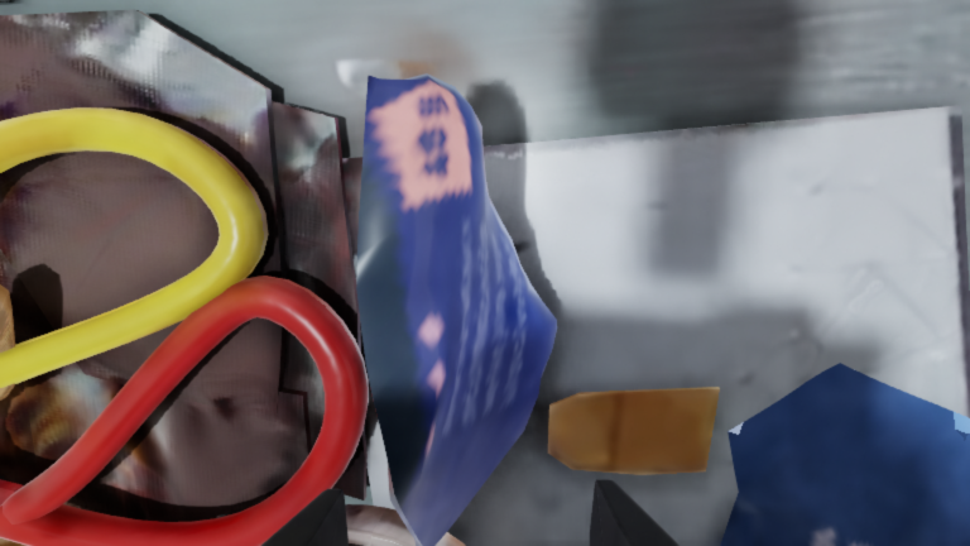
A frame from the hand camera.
**Quick one: is the large scissors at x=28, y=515 leftward of the tool tip?
[a] Yes [b] No**
a

**From the wrist camera, does pixel x=241, y=301 show up left or right of the gripper?
[a] left [b] right**
a

**how far up or down should you move the gripper, in its own frame, to line up on the blue bag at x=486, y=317?
[a] 1 inch down [b] 1 inch up**
b

**Does pixel x=427, y=191 lie closer than 4 inches to the tips of the claw?
[a] Yes [b] No**
a

**I need to know whether pixel x=508, y=473 is less than 6 inches from the hand's fingertips.
[a] Yes [b] No**
a

